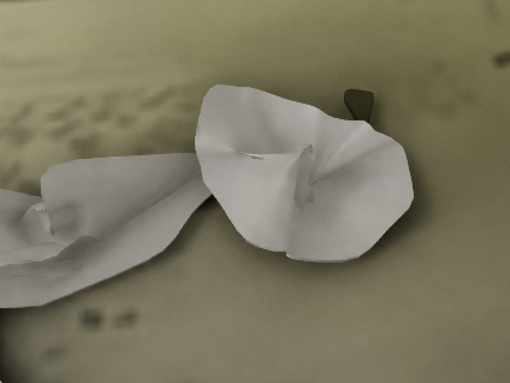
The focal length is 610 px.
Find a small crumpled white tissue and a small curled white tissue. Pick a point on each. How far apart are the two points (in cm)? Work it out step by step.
Small crumpled white tissue: pixel (308, 210), depth ≈ 15.5 cm
Small curled white tissue: pixel (78, 253), depth ≈ 16.3 cm
Gap across the image ≈ 6.1 cm
Depth gap = 16.3 − 15.5 = 0.8 cm
Straight-line distance = √(gap across the image² + depth gap²) = √(6.1² + 0.8²) = 6.2 cm
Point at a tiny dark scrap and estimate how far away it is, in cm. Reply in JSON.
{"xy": [355, 100], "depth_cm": 17.6}
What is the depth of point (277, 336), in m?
0.147
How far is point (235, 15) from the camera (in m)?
0.203
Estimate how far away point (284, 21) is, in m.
0.199
